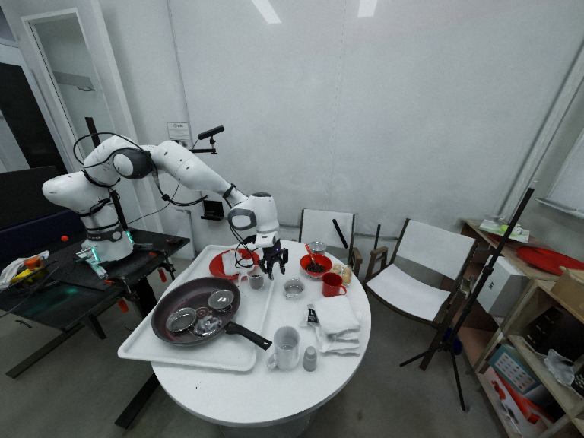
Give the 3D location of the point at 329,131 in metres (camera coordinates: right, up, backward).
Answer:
(0.274, 0.640, -1.498)

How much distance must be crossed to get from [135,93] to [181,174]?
1.641m

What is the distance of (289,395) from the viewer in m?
0.583

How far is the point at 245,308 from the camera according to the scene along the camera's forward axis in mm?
845

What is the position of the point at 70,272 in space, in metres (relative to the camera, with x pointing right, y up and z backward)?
(-0.950, -0.230, -0.880)

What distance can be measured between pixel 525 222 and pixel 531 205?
0.115 meters

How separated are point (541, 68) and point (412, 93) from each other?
25.17 inches

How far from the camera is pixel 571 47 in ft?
3.547

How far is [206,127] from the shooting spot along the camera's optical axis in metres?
1.686

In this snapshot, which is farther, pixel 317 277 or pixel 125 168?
pixel 317 277

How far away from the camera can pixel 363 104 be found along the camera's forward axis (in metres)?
1.385

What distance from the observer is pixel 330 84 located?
1.378m

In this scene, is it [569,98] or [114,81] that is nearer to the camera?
[569,98]

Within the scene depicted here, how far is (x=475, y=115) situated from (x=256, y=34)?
1.492m

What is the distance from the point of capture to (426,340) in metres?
1.492

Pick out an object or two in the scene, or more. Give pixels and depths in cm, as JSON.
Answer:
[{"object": "chair", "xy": [382, 285], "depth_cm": 143.5}, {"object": "small steel pan", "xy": [179, 316], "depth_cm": 79.7}, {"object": "round metal pot", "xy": [292, 287], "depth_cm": 96.1}, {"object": "dark frying pan", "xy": [204, 287], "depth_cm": 92.3}, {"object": "white cup", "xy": [289, 357], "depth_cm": 61.0}, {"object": "folded towels", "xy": [331, 309], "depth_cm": 76.2}]

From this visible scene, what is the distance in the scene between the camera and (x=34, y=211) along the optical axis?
1.057 meters

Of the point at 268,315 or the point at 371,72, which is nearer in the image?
the point at 268,315
